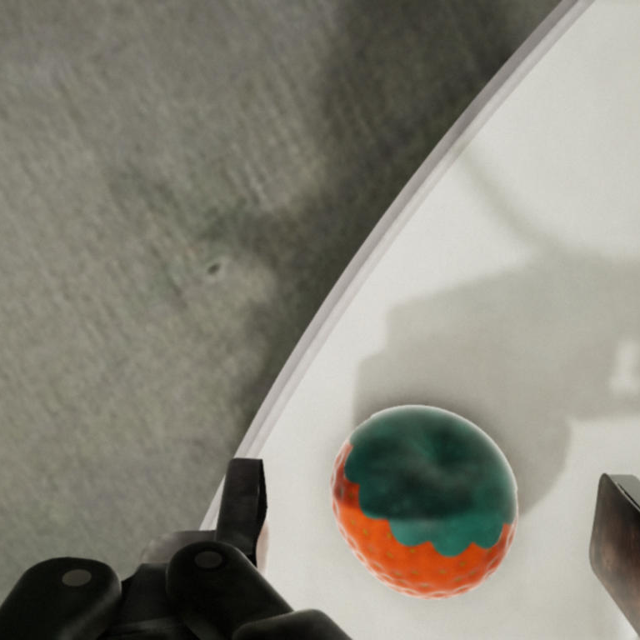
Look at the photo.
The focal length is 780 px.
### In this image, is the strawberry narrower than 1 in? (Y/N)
N.

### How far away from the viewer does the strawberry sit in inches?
6.3

